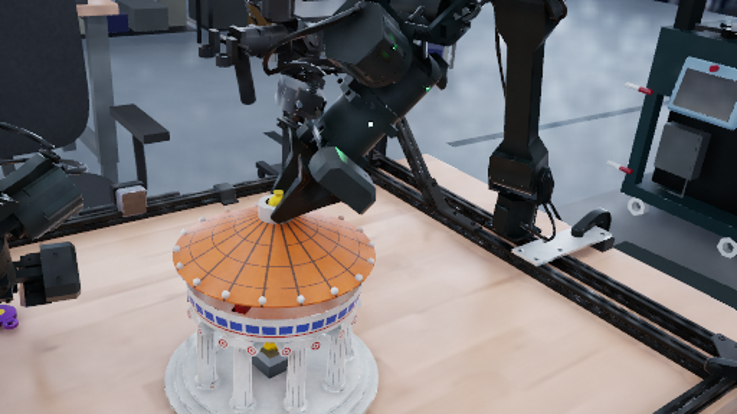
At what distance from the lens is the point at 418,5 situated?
25.66 inches

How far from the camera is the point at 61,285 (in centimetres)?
75.6

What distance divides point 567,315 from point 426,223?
304mm

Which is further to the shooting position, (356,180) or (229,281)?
(229,281)

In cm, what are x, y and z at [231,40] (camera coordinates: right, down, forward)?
(-25.5, -30.9, 131.7)

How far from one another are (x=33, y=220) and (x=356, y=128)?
318 mm

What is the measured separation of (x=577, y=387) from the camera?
2.688 feet

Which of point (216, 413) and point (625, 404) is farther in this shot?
point (625, 404)

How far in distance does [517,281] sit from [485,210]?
0.632 feet

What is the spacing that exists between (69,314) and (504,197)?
0.62 metres

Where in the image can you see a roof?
(308, 246)

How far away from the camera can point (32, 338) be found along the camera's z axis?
2.712ft

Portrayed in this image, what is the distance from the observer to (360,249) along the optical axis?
0.73m

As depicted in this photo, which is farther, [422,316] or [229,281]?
[422,316]

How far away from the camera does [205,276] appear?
0.66 metres

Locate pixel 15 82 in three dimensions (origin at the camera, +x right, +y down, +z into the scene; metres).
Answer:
(-0.959, -0.338, 1.923)

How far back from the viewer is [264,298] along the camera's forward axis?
637mm

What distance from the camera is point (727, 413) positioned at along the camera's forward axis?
83.0 centimetres
